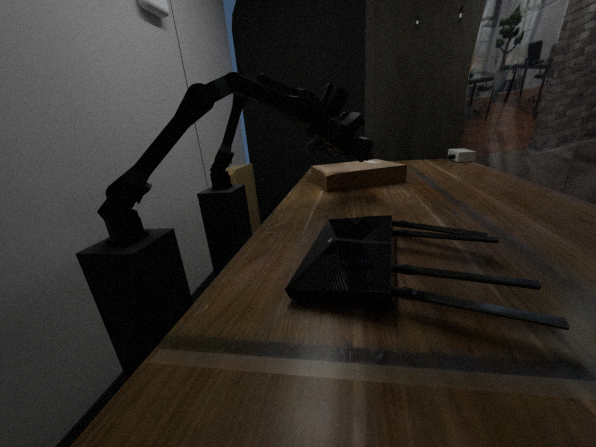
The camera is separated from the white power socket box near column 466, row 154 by 1164 mm.
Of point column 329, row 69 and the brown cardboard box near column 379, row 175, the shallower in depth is the brown cardboard box near column 379, row 175.
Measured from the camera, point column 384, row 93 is 2293 mm away.
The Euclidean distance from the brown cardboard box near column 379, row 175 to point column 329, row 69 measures 1795 mm.
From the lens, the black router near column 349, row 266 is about 364 mm away.
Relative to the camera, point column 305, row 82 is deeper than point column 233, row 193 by 1322 mm.
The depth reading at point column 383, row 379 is 240 mm.
